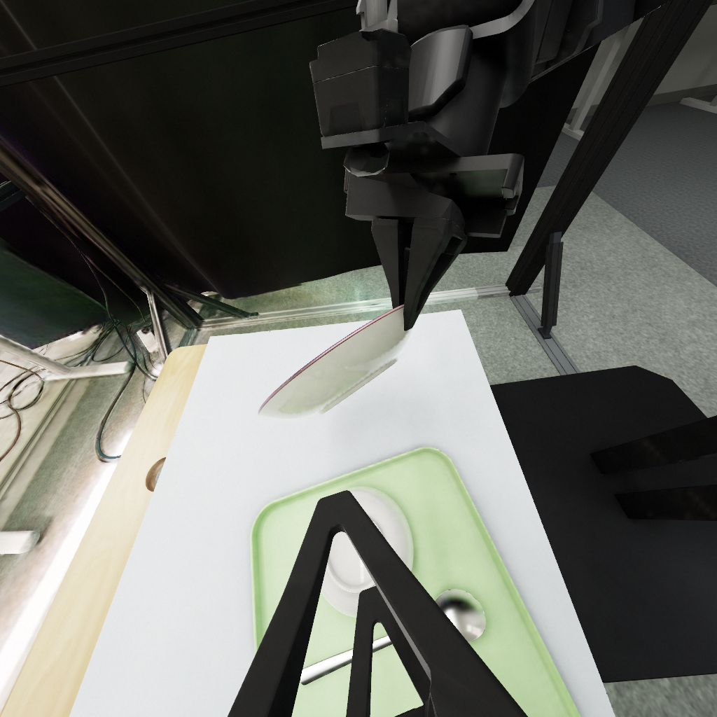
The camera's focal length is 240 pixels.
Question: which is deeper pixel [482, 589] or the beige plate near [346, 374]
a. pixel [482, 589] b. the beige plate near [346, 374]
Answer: a

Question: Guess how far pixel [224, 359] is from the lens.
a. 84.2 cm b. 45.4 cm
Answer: b

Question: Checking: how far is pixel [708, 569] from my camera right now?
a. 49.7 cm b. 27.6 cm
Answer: a

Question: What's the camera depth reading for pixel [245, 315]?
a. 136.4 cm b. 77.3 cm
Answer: a

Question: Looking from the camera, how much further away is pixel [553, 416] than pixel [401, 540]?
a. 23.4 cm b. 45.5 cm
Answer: b

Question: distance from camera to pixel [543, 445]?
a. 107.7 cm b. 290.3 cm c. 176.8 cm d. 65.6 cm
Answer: d

